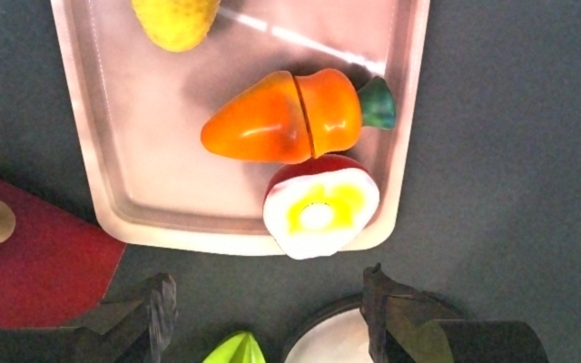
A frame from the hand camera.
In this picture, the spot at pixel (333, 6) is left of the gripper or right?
right

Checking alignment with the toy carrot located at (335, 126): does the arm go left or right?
right

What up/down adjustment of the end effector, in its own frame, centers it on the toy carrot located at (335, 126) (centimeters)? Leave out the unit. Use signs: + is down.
-4.7

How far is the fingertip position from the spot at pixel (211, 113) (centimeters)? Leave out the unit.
9.9

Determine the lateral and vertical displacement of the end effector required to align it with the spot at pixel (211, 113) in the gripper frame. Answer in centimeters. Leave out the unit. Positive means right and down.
-3.0, -4.6

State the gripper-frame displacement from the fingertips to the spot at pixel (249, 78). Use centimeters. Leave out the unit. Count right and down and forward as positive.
-1.2, -6.3, 7.7

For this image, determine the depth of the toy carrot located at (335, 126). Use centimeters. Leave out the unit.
21.8

